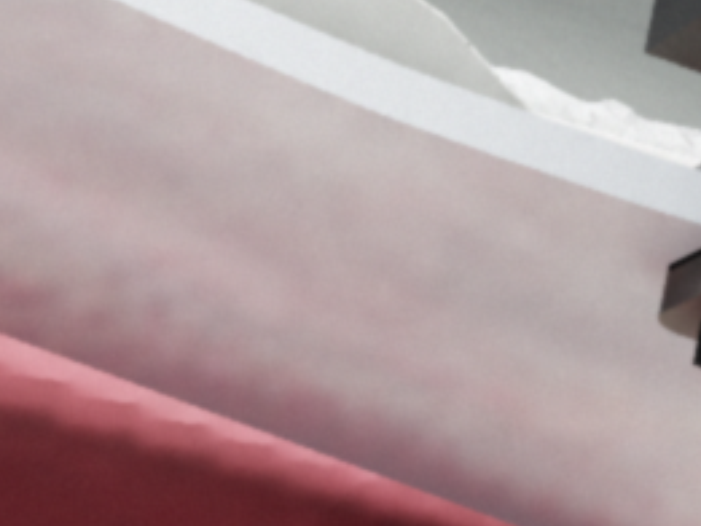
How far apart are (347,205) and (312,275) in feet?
0.08

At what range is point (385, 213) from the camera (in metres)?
0.53

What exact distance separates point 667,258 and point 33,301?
0.11 meters

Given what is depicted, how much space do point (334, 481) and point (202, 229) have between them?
0.349 ft

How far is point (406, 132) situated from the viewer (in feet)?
1.65

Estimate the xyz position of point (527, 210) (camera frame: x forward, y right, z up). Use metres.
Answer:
(0.518, 0.019, 0.006)

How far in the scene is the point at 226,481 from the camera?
2.074 ft

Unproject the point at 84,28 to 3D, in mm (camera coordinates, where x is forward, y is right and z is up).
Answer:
(498, -27, 24)

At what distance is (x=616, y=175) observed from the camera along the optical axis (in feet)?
1.66

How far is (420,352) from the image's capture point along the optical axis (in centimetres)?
56.8

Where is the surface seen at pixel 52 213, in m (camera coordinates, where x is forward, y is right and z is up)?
(0.558, -0.034, 0.006)

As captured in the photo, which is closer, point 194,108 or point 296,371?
point 194,108

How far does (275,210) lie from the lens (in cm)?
53.6

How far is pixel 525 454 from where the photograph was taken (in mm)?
604

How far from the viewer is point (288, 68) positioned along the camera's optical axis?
0.49 metres

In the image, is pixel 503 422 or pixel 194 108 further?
pixel 503 422

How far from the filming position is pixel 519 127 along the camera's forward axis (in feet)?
1.65

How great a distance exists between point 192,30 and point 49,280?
102 mm

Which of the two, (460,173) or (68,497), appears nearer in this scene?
(460,173)

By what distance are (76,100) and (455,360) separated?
6.9 cm

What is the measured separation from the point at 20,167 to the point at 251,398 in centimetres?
8.6
